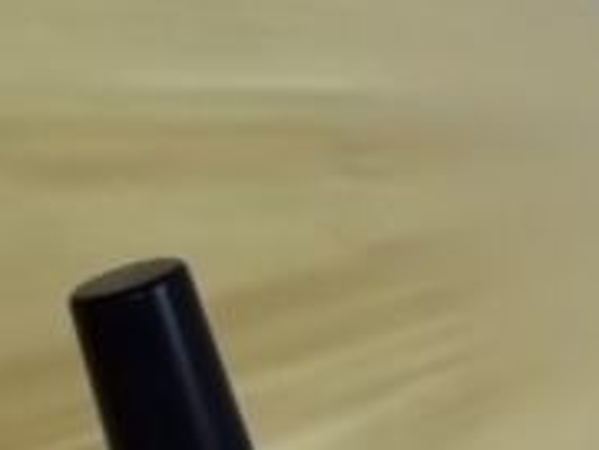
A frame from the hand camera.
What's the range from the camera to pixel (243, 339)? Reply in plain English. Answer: Maybe 17.5 in.
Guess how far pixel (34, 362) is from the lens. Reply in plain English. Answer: Depth: 14.5 in.
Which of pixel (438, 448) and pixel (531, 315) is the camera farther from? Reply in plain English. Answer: pixel (531, 315)
